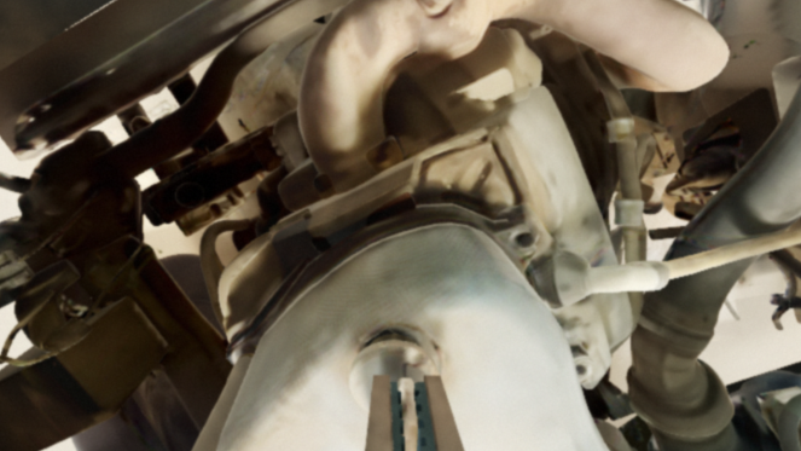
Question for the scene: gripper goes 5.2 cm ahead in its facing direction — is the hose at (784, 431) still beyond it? yes
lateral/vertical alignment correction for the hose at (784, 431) 29.0 cm to the right and 14.7 cm down.
